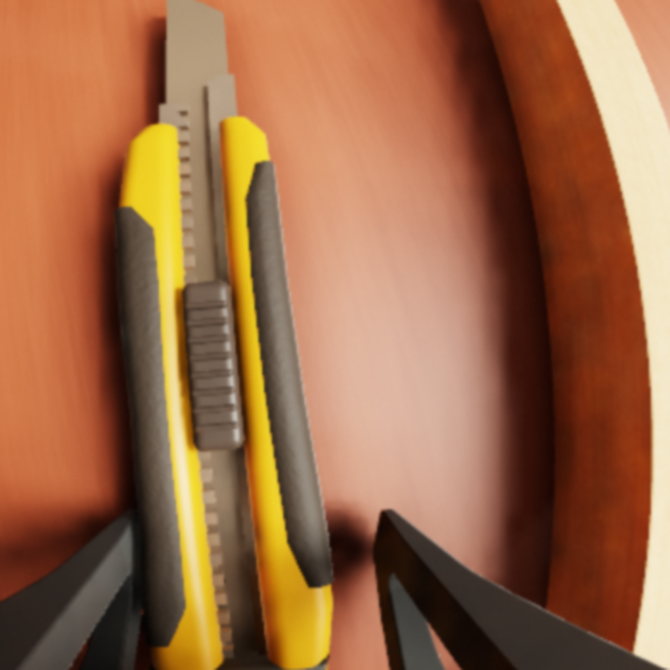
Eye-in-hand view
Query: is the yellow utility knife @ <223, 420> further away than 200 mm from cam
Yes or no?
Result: no
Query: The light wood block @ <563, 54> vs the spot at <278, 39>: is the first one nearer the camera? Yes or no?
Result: yes
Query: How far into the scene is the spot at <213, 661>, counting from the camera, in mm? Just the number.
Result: 86
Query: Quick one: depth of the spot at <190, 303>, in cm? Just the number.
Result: 9.3
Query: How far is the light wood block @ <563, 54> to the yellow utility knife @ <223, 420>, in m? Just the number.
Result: 0.126
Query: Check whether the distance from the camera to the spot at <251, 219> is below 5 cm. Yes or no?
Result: no
